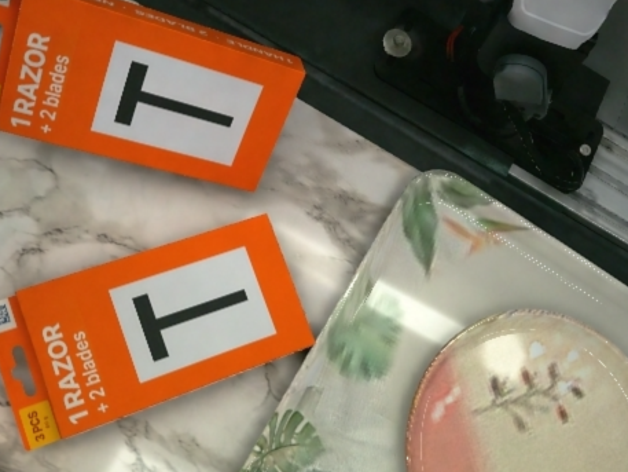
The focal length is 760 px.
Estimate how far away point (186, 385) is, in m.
0.503
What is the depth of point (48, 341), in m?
0.489
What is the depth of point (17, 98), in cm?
47.2
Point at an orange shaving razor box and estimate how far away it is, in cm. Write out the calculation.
Location: (107, 106)
Opposite edges: (109, 156), (146, 8)
Apparent span = sqrt((146 - 109)^2 + (156 - 8)^2) = 153 px
Real span ≈ 10.1 cm
Depth = focal length * real span / apparent span = 760 * 10.1 / 153 = 50.2 cm
